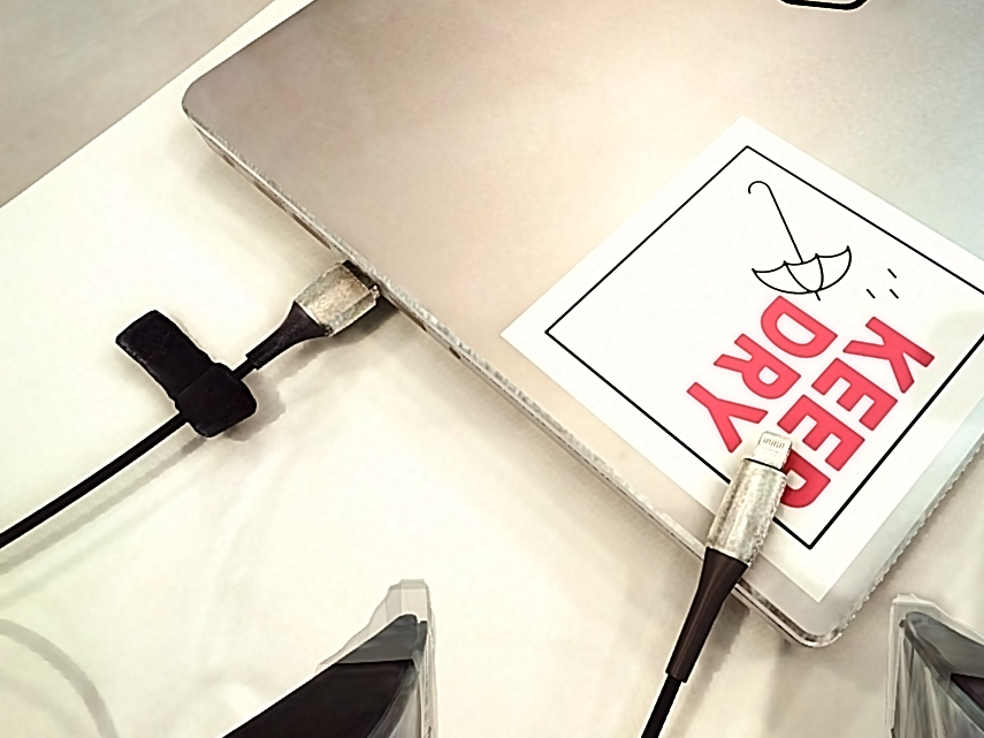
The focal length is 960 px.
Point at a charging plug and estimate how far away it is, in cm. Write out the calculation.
Location: (747, 531)
Opposite edges: (675, 678), (779, 434)
Size in the image = √((779 - 675)² + (678 - 434)²) = 265 px
Real size ≈ 5.1 cm
Distance = focal length × real size / size in the image = 960 × 5.1 / 265 = 18.5 cm
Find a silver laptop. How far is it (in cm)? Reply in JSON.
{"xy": [862, 91], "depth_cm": 25.8}
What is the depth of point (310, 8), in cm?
29.2
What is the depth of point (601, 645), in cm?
20.4
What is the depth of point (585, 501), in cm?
22.2
